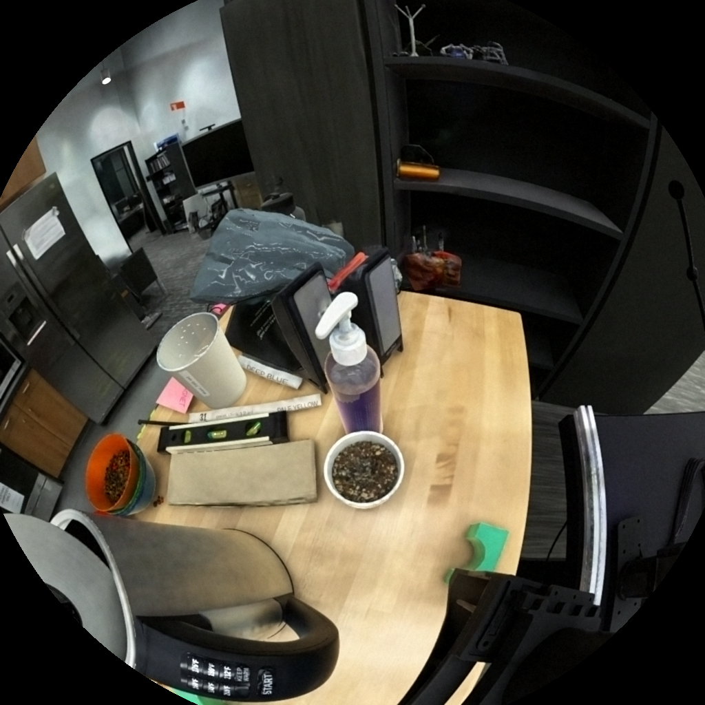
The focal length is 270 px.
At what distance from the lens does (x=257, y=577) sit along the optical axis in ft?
0.543

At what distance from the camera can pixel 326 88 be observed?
1.777 feet

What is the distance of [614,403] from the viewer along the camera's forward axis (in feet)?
3.409

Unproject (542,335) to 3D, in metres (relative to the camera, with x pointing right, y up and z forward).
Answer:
(1.055, 0.094, 1.213)

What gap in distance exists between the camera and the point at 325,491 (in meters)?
0.285

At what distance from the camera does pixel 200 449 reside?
0.318 metres

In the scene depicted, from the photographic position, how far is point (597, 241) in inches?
27.32

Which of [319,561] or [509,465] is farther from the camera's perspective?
[509,465]

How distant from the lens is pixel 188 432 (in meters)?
0.331

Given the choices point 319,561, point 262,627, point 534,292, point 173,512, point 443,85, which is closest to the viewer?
point 262,627

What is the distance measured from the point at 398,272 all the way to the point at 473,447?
0.294 metres

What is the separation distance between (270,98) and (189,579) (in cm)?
116.3

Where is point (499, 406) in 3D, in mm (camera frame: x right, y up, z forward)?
(206, -76, 327)

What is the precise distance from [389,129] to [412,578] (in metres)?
1.021

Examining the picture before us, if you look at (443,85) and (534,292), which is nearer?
(443,85)

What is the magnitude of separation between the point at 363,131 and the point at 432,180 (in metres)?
0.286

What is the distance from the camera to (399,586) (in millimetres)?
203
